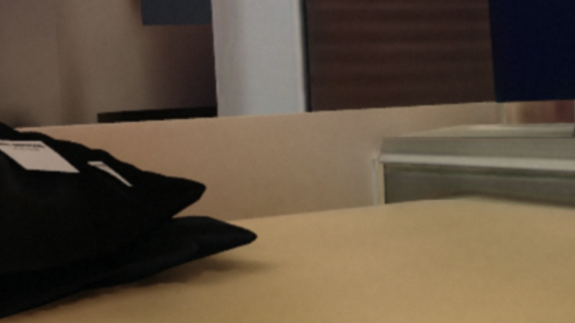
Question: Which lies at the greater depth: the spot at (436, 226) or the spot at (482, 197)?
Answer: the spot at (482, 197)

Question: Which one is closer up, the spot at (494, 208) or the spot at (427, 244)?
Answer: the spot at (427, 244)

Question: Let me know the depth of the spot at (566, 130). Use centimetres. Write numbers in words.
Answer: ninety-one centimetres

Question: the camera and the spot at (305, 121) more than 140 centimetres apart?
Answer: nope

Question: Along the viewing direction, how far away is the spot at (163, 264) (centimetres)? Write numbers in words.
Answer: fifty-seven centimetres

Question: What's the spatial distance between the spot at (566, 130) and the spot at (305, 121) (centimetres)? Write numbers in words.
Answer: twenty-eight centimetres

